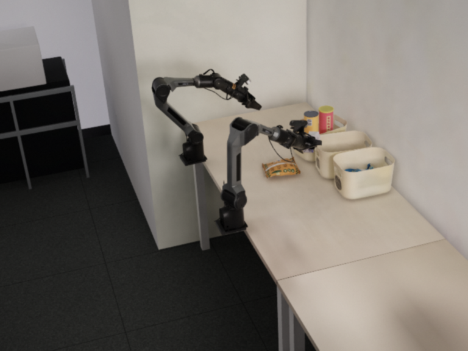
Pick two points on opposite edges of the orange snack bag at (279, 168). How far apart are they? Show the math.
True span ≈ 15.4 cm
Edge pixels: (263, 171), (297, 165)
Apparent span = √((297 − 263)² + (171 − 165)²) = 35 px
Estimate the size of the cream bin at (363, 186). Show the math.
True span ≈ 25.1 cm
Edge pixels: (334, 178), (393, 167)
Apparent span = √((393 − 334)² + (178 − 167)²) = 60 px
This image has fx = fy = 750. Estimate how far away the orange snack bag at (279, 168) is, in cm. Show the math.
Distance from the camera = focal length × true span ÷ apparent span = 750 × 15.4 ÷ 35 = 330.0 cm
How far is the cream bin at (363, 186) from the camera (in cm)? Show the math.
Distance from the camera = focal length × true span ÷ apparent span = 750 × 25.1 ÷ 60 = 313.8 cm
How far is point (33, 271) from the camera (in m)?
4.10
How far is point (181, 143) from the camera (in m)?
3.93
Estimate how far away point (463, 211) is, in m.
2.72
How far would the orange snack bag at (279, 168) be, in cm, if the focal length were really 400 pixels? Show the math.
Distance from the camera = focal length × true span ÷ apparent span = 400 × 15.4 ÷ 35 = 176.0 cm
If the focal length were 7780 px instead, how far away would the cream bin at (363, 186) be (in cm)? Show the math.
Distance from the camera = focal length × true span ÷ apparent span = 7780 × 25.1 ÷ 60 = 3254.6 cm
